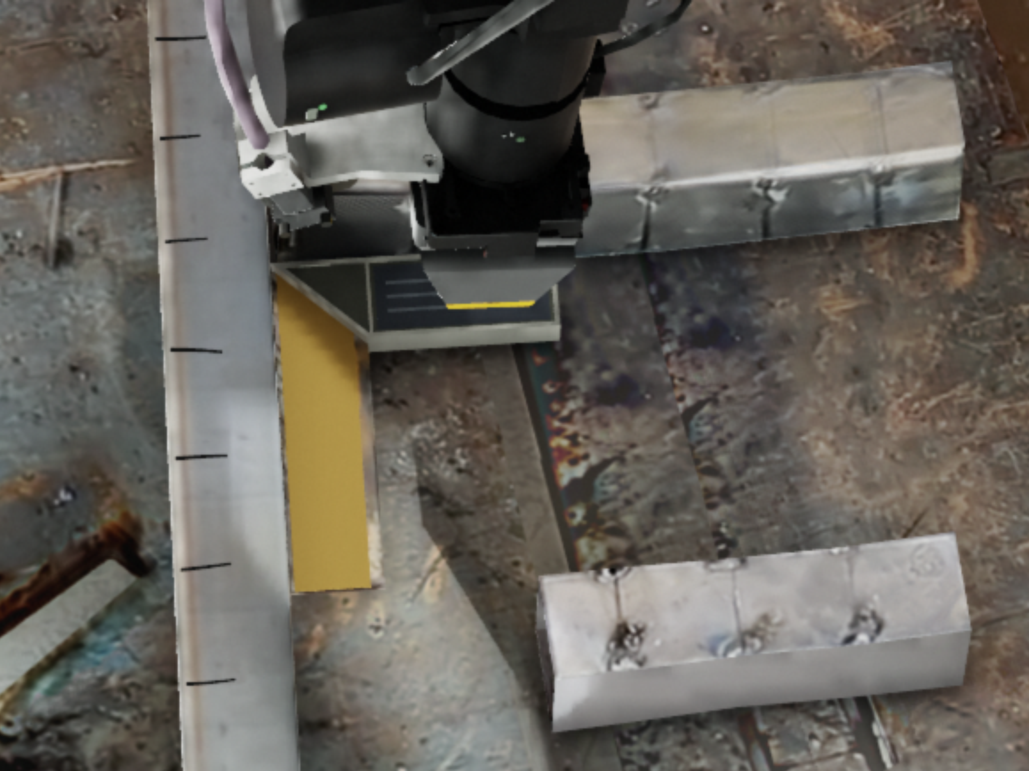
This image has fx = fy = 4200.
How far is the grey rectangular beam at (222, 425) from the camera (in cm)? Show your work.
Real size: about 4.7 cm
Edges: (167, 429), (278, 423)
Size in the image = sqrt((278 - 167)^2 + (429 - 423)^2) = 111 px
Distance = focal length * real size / size in the image = 4200 * 4.7 / 111 = 177.8 cm
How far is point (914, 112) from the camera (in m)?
1.84
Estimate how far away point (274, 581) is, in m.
1.74
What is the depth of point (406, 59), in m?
1.49
